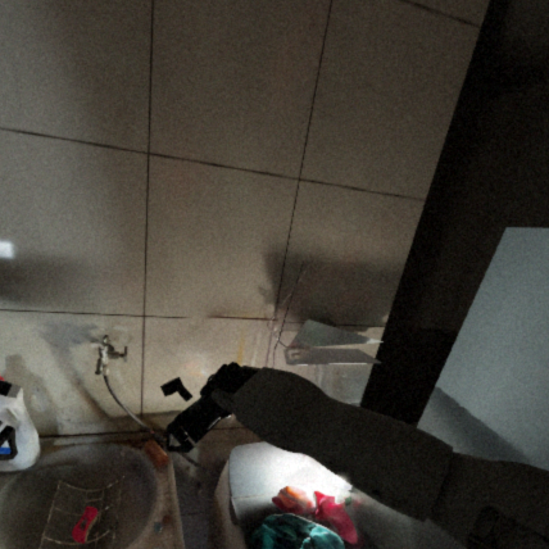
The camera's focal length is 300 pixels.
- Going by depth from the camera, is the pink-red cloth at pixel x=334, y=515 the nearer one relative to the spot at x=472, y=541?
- No.
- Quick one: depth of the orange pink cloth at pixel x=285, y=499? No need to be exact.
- 0.73 m.
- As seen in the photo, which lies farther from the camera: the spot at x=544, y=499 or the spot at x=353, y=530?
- The spot at x=353, y=530.
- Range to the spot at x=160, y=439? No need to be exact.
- 0.88 m.
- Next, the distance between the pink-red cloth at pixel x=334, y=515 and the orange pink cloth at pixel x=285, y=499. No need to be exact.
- 0.13 m.
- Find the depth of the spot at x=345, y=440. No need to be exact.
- 0.37 m.
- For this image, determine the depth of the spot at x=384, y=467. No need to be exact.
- 0.34 m.
